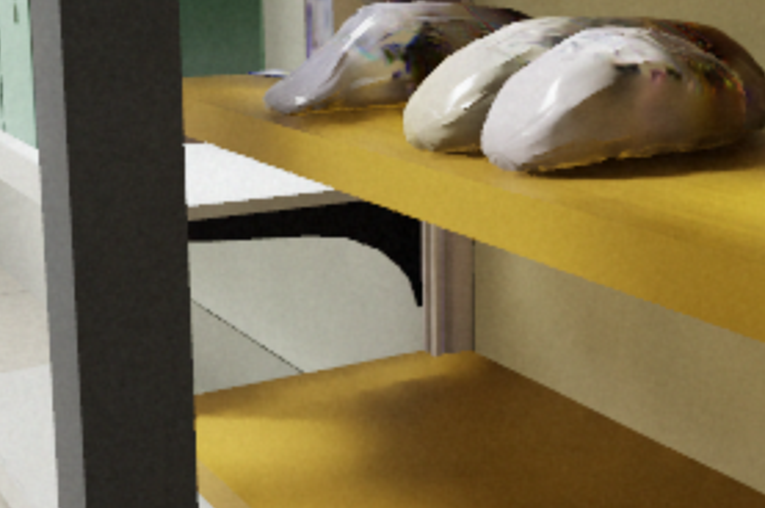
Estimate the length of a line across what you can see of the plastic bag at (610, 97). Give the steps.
Real size: about 7.0 cm
Opposite edges: (601, 27), (618, 157)
Apparent size = sqrt((618 - 601)^2 + (157 - 27)^2) = 131 px
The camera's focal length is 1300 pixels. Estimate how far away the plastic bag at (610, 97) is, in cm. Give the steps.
Distance from the camera = focal length * real size / apparent size = 1300 * 7.0 / 131 = 69.5 cm
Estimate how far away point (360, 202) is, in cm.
120.9
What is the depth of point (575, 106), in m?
0.620
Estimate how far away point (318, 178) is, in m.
0.759
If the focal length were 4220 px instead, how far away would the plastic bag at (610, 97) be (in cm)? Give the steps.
Distance from the camera = focal length * real size / apparent size = 4220 * 7.0 / 131 = 225.5 cm
